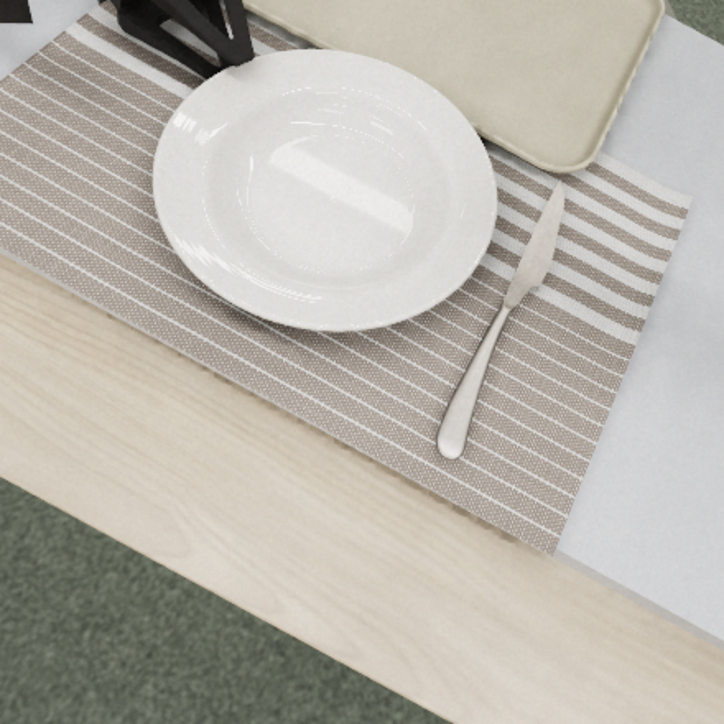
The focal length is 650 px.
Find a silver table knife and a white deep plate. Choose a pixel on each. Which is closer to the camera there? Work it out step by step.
Silver table knife: at (454, 428), depth ≈ 38.4 cm
White deep plate: at (315, 135), depth ≈ 44.5 cm
Depths: 38.4 < 44.5
Answer: silver table knife
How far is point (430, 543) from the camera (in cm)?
38.4
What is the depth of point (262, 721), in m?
0.881
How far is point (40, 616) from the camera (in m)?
0.875
